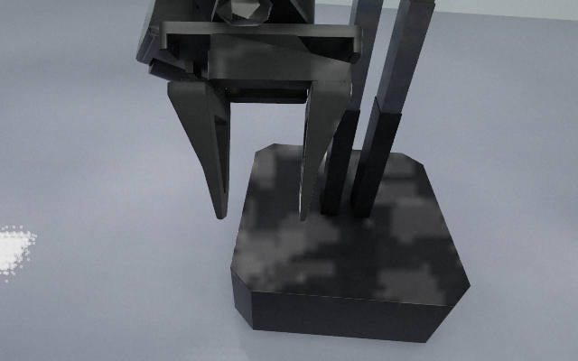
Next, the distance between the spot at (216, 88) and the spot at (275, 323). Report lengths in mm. 830 mm
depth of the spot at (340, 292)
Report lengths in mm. 793 mm
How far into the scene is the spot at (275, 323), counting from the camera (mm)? 889 mm
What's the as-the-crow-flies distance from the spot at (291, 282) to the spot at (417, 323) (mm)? 347 mm
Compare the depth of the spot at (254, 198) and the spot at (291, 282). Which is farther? the spot at (254, 198)
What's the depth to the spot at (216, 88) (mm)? 183 mm
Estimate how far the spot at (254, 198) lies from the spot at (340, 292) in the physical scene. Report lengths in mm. 387 mm
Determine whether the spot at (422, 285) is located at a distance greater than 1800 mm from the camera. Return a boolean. false
